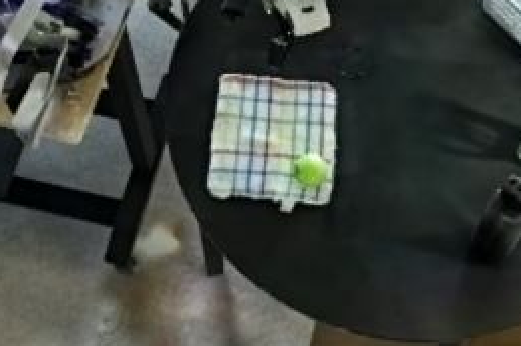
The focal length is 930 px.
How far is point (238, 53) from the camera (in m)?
2.03
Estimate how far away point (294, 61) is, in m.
2.04
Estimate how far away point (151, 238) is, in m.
2.67
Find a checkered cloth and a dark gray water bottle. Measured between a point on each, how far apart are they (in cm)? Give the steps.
Checkered cloth: at (262, 119), depth ≈ 198.0 cm
Dark gray water bottle: at (491, 244), depth ≈ 182.7 cm
Offset across the image ≈ 54.0 cm
Depth offset = 198.0 - 182.7 = 15.3 cm
Total distance = sqrt(offset across the image^2 + depth offset^2) = sqrt(54.0^2 + 15.3^2) = 56.1 cm
